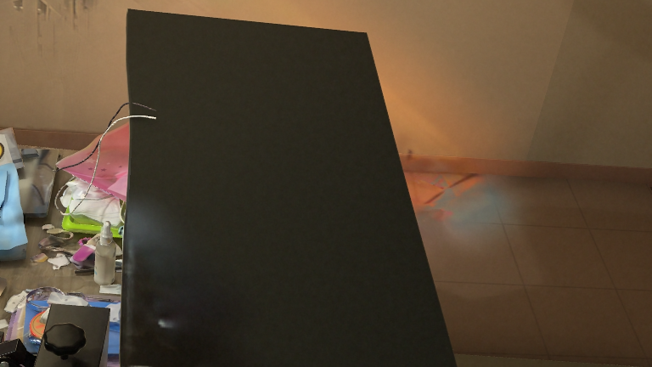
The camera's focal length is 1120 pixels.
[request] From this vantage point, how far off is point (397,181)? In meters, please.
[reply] approx. 2.23 meters
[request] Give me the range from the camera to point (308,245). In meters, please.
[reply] approx. 2.03 meters
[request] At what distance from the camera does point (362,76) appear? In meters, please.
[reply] approx. 2.54 meters
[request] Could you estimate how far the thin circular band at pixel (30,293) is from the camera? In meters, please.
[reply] approx. 2.19 meters
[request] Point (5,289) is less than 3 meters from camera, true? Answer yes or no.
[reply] yes
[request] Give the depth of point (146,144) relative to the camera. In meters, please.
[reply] approx. 2.20 meters
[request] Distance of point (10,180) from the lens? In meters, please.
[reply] approx. 2.40 meters
